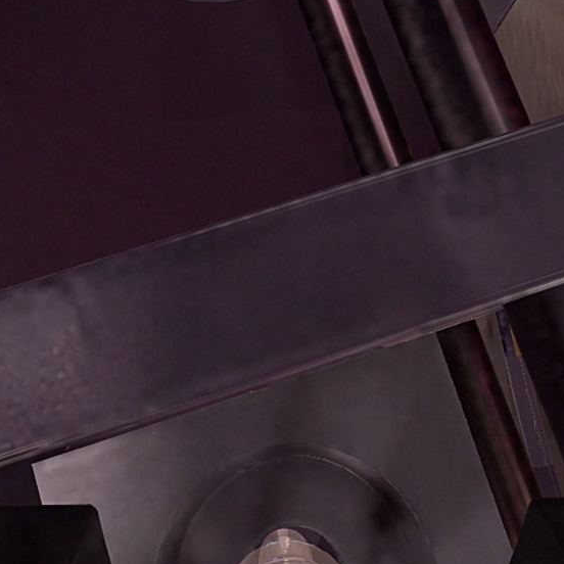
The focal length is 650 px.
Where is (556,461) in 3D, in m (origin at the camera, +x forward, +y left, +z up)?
(0.832, -0.348, -0.227)

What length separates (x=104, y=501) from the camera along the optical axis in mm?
154

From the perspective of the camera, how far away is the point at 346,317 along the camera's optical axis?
6.38 inches

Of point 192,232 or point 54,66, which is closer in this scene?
point 192,232

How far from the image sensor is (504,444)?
0.366 m

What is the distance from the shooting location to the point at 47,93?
0.452 meters

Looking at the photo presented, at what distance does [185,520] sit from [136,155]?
0.326m

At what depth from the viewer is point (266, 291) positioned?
163 mm

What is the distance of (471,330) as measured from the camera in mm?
378

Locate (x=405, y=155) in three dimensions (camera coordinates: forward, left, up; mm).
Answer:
(395, -75, 77)

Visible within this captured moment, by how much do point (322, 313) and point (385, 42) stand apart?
0.350m

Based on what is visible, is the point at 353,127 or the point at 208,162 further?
the point at 208,162

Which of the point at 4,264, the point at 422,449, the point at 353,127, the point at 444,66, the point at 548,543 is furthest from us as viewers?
the point at 4,264

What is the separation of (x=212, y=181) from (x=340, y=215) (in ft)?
0.942

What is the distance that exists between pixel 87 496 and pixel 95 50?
38.2 cm

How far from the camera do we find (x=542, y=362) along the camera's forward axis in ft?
0.748

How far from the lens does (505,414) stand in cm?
37.2

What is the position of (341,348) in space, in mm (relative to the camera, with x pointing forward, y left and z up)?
(162, -15, -17)

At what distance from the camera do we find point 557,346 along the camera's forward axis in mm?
223

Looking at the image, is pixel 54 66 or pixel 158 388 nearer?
pixel 158 388

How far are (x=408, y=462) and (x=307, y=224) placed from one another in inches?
2.50

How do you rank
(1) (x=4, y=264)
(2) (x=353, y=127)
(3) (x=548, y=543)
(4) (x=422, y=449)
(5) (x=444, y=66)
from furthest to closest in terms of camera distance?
(1) (x=4, y=264) → (2) (x=353, y=127) → (5) (x=444, y=66) → (4) (x=422, y=449) → (3) (x=548, y=543)

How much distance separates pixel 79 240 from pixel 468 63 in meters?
0.291
